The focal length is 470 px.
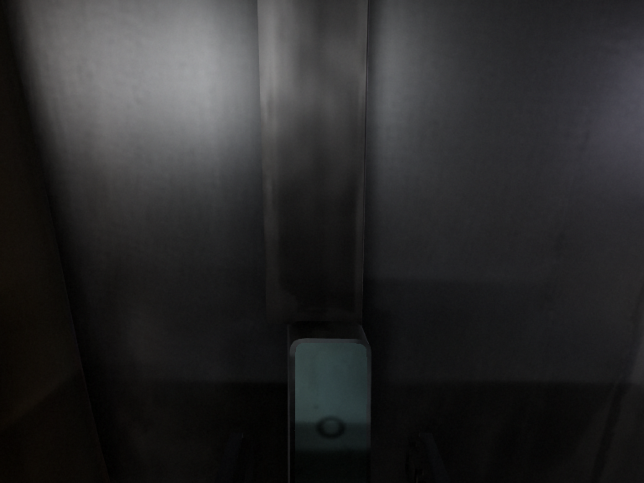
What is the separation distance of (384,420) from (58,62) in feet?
0.461

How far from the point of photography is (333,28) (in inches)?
4.17

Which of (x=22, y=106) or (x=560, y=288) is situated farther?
(x=560, y=288)

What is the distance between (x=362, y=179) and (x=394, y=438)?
9.1 centimetres

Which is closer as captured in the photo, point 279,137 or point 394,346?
point 279,137

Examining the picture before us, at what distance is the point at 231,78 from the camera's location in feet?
0.392

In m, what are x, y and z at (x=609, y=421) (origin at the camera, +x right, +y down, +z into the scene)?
(0.094, 0.059, 0.153)

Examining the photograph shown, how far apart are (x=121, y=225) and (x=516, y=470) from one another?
0.152 m

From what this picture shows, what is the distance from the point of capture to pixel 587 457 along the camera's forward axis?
15.8cm

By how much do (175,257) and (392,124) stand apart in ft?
0.235

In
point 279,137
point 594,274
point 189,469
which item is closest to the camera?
point 279,137

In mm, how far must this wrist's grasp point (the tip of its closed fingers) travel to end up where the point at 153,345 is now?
63

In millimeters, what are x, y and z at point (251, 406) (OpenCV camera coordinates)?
(-23, 54, 151)

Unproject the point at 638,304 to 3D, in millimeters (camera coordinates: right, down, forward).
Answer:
(95, 19, 140)

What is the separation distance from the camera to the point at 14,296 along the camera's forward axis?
0.117 meters

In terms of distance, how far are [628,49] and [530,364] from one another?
9.2cm

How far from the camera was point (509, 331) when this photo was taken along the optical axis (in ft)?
0.468

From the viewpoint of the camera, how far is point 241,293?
139mm

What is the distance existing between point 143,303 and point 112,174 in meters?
0.039

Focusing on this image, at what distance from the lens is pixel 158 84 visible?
0.394ft

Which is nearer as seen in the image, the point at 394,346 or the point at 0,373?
the point at 0,373

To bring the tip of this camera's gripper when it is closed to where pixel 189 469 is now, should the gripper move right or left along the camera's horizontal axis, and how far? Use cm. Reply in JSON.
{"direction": "left", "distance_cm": 4.8}

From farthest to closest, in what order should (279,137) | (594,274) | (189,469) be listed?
1. (189,469)
2. (594,274)
3. (279,137)

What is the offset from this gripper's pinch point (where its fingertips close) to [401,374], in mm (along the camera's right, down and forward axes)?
(22, -20, 10)

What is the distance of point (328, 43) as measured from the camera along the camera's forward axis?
0.107 meters

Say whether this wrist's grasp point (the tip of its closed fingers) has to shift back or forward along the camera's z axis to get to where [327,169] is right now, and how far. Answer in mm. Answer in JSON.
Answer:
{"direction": "back", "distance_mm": 22}

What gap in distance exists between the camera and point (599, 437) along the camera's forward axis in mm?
155
